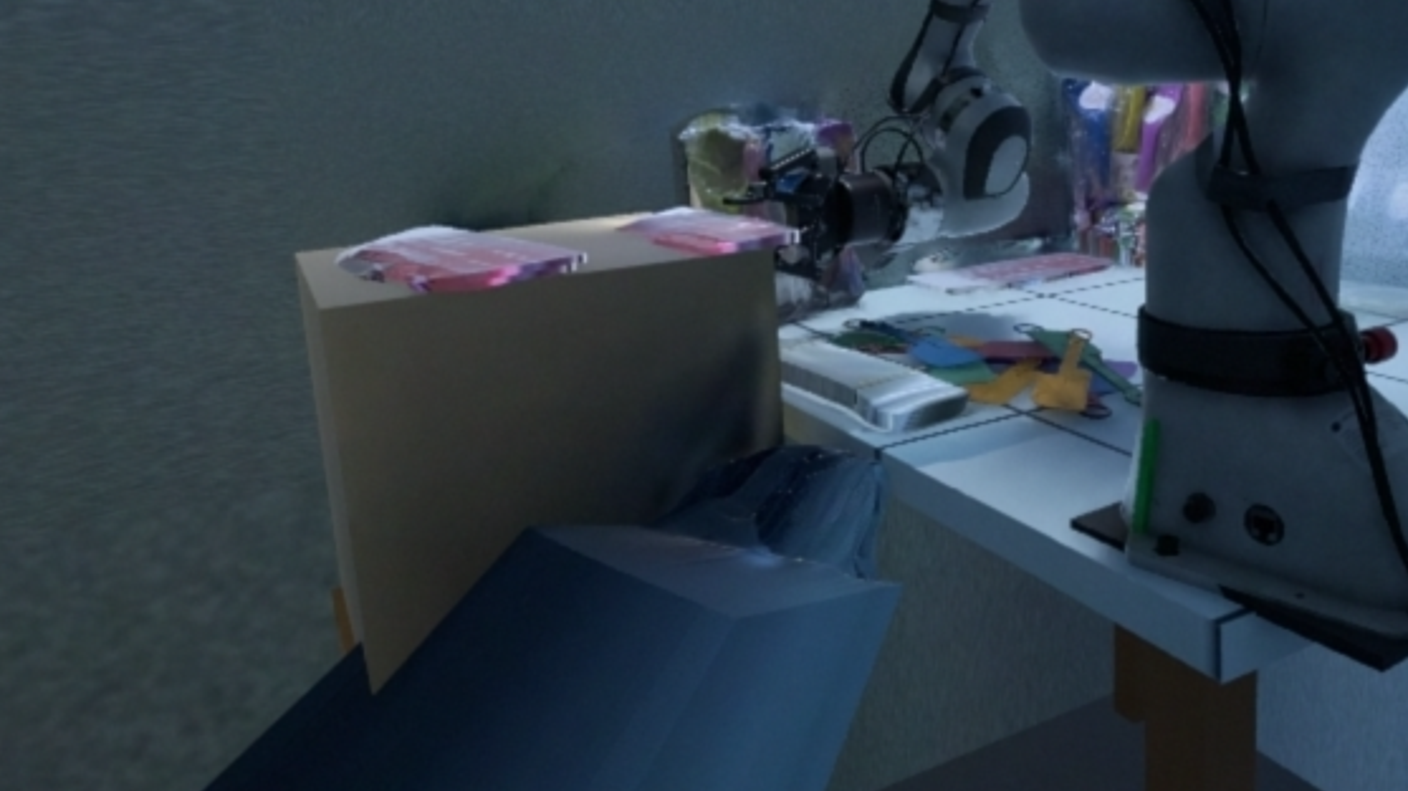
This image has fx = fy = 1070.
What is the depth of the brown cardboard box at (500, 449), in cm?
84.8
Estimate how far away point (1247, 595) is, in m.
0.580
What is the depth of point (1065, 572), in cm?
67.0
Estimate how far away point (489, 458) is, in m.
0.822
